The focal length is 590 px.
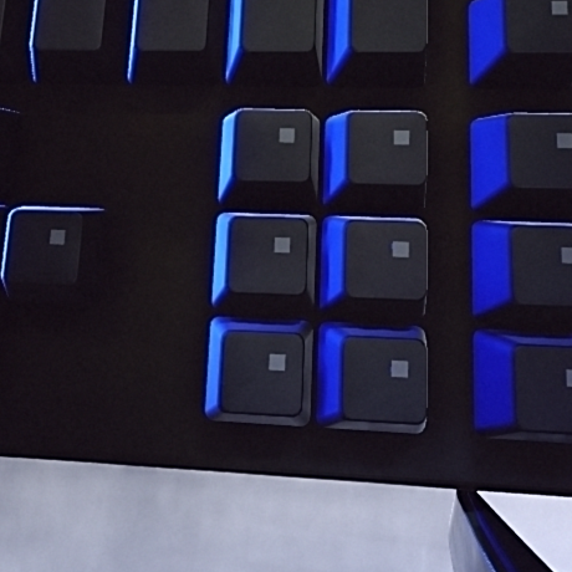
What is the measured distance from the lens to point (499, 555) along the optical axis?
95 mm

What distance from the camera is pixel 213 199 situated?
4.20 inches

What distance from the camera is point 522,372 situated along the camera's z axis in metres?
0.093

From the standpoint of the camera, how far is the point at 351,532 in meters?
0.144

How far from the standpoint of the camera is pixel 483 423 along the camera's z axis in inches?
3.92

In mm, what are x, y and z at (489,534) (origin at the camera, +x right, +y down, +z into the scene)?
(32, 39, 99)

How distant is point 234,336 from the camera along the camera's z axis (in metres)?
0.095

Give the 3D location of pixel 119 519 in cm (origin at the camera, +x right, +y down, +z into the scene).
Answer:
(-3.9, 5.4, 13.9)

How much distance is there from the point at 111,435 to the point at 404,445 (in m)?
0.050

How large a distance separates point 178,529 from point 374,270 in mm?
83

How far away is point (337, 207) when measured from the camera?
0.343 feet

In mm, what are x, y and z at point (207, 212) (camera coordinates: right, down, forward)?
(-14, -14, 107)

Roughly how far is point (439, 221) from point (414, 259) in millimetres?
14

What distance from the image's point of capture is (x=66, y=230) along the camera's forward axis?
3.85 inches

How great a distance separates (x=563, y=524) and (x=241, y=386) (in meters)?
0.100

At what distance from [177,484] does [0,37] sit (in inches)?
4.05

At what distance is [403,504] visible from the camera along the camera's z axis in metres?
0.146

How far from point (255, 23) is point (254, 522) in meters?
0.109
